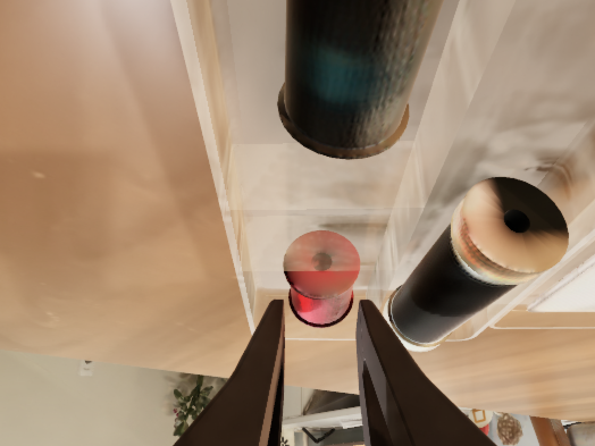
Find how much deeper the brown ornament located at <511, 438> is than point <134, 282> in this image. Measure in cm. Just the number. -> 127.3
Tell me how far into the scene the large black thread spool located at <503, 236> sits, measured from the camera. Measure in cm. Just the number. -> 8.2
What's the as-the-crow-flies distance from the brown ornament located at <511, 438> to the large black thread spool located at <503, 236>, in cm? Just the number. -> 163.3
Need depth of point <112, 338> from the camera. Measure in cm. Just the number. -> 20.4
